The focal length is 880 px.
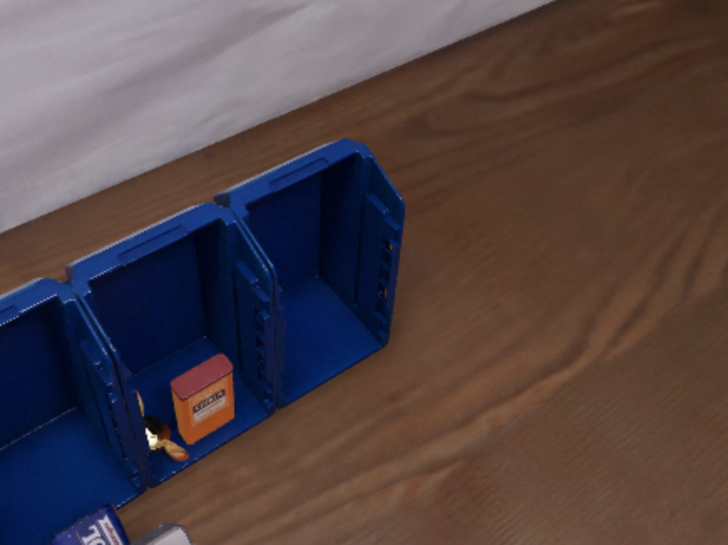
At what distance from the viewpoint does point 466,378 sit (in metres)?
0.645

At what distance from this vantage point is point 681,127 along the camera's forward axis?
0.833m

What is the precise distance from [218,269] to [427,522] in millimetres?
211

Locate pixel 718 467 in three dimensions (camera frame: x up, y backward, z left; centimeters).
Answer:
(-13.3, -62.3, -24.3)

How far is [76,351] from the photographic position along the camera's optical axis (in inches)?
19.66

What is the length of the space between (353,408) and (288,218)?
141mm

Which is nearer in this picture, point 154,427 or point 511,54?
point 154,427

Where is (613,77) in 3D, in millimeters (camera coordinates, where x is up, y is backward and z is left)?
(195, -869, -247)

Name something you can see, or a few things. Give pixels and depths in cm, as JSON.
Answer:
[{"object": "orange candy box", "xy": [198, 392], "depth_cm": 54.4}]

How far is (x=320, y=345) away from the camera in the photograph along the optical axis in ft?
2.114

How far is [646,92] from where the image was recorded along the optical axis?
2.820 ft

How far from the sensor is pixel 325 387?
62.9cm

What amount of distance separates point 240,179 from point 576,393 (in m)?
0.322

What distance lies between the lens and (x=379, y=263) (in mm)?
592

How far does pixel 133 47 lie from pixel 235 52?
0.100 m

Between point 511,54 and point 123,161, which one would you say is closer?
point 123,161

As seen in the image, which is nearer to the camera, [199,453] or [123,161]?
[199,453]

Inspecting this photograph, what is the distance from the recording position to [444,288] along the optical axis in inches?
27.24
